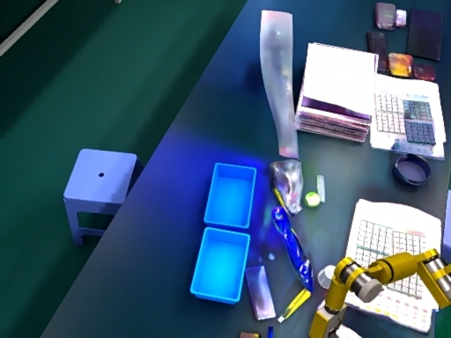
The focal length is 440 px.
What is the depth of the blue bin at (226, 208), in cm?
168.8
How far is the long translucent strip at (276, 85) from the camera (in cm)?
210.6
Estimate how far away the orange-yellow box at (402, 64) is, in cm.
208.2
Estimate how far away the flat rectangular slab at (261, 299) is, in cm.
149.4
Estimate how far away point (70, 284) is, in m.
2.297
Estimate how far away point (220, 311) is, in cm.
147.2
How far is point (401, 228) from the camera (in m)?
1.652
